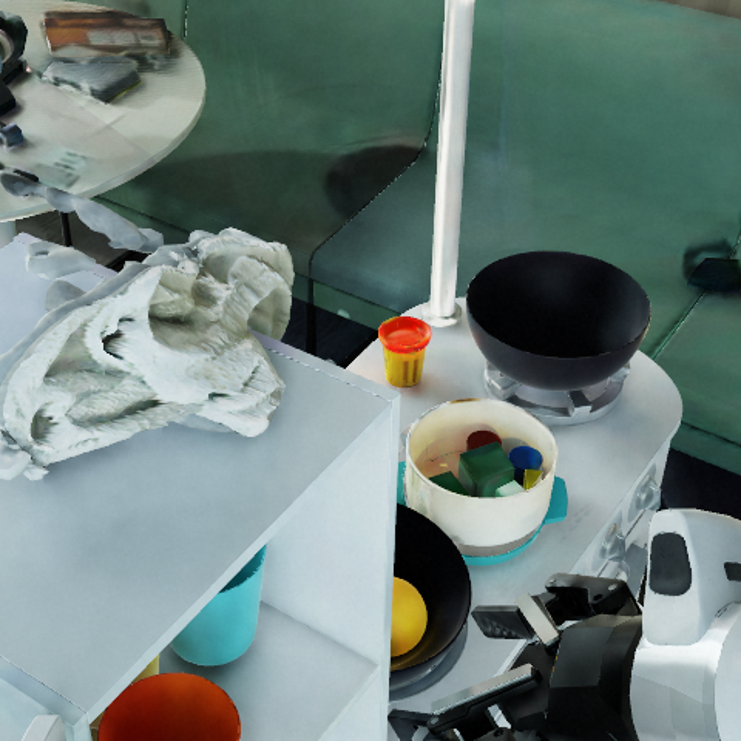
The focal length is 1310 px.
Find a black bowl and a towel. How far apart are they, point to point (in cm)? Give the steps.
Black bowl: at (548, 323), depth ≈ 129.4 cm
Towel: at (172, 309), depth ≈ 67.2 cm
Offset in the image plane ≈ 33.4 cm
Depth offset = 129.4 − 67.2 = 62.2 cm
Total distance = √(offset in the image plane² + depth offset²) = √(33.4² + 62.2²) = 70.6 cm
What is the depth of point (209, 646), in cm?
80.7
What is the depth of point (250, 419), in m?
0.66
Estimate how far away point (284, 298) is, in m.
0.76
